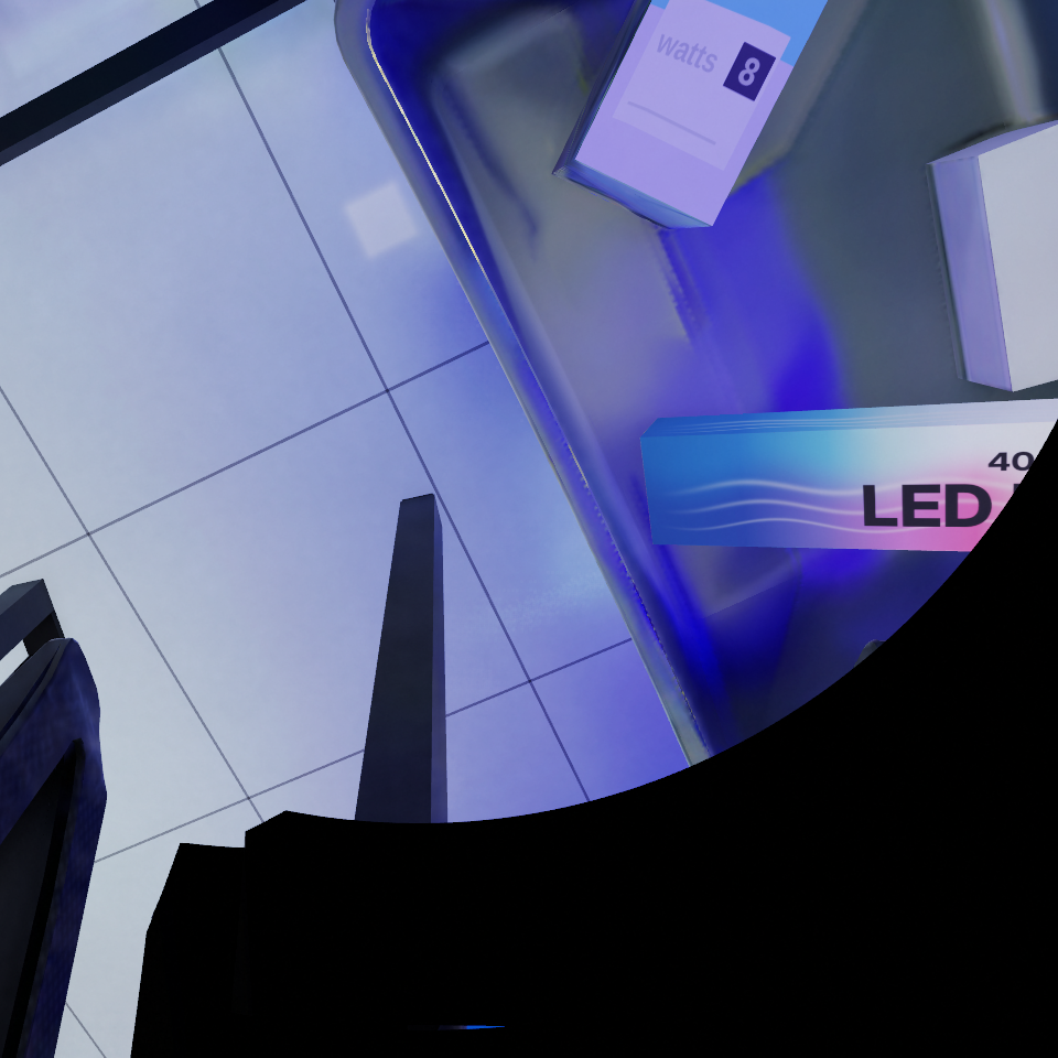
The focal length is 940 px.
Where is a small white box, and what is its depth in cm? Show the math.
Pixel: (986, 230)
Edges: (1005, 133), (1043, 383)
Size in the image = √((1043 − 1005)² + (383 − 133)²) = 253 px
Actual size ≈ 14.7 cm
Depth = focal length × actual size ÷ size in the image = 940 × 14.7 ÷ 253 = 54.6 cm
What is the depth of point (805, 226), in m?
0.600
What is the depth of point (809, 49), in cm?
57.1
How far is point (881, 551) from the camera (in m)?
0.644
